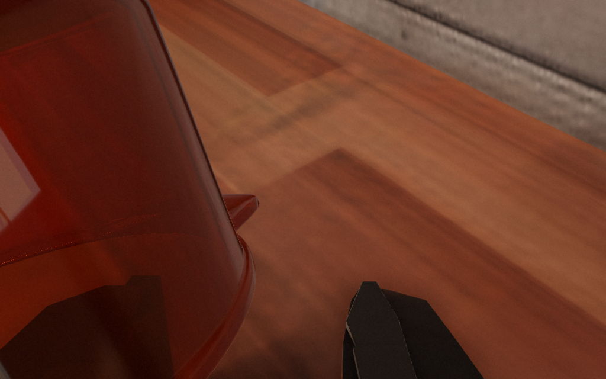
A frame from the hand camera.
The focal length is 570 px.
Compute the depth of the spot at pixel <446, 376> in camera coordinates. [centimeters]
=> 6.0
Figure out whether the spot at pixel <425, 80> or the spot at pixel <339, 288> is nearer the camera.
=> spot at pixel <339, 288>
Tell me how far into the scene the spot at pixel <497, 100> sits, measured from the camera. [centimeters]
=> 15.6
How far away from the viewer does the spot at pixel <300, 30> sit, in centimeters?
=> 19.0
